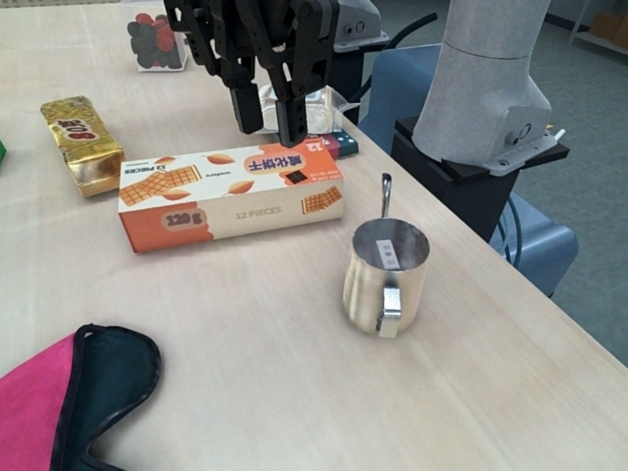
As seen in the photo, which lies farther from the camera: the silver metal pitcher @ (x=377, y=311) or the gold snack packet @ (x=82, y=155)? Format: JSON
=> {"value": "gold snack packet"}
Tell me the distance from the camera to the point at (x=494, y=453). Give it in cm. No need to be exact. Format: JSON
=> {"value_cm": 27}
please estimate depth for the point at (x=191, y=305)
Give it in cm. No need to be exact. Format: JSON
=> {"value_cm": 36}
Can you estimate how far the silver metal pitcher @ (x=377, y=311) is from the gold snack packet @ (x=82, y=155)? Give it in cm. No need to be exact. Format: JSON
=> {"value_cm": 37}
Give an estimate of the distance between the point at (x=191, y=305) and the point at (x=0, y=450). Give it in cm. No need to be exact. Format: JSON
=> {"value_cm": 15}
